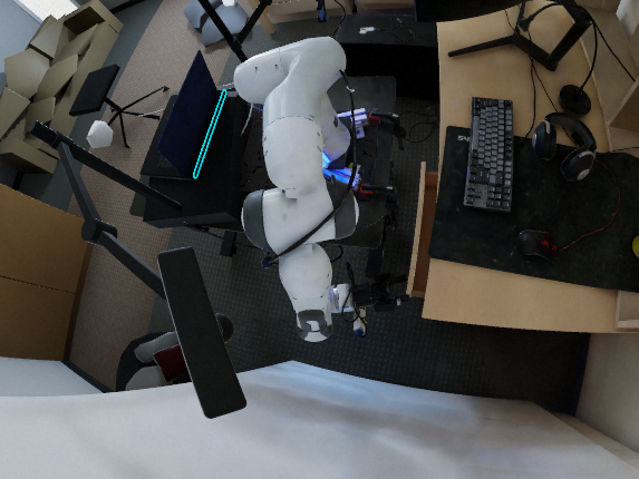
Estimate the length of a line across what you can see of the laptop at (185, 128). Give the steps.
True size ≈ 40.2 cm
Endpoints: (167, 178), (208, 68)
Apparent size = √((208 − 167)² + (178 − 68)²) = 117 px
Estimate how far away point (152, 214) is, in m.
1.151
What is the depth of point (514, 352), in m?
1.206
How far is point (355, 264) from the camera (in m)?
1.652
